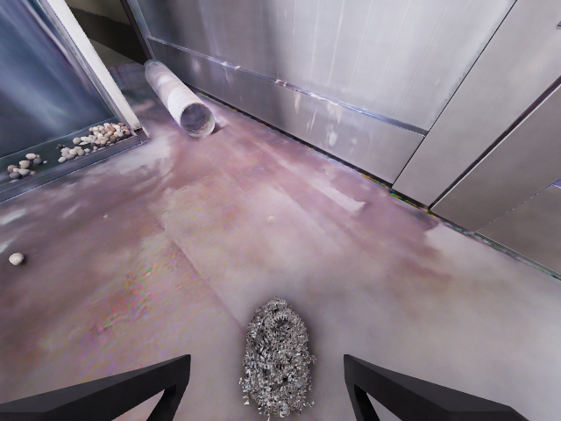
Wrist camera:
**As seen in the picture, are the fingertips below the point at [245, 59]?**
yes

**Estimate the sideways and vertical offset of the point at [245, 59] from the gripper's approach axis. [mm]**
left 52 millimetres, up 377 millimetres

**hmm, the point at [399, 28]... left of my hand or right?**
right

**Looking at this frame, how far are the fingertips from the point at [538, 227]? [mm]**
269 millimetres

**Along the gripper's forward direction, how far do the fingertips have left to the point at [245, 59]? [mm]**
160 millimetres

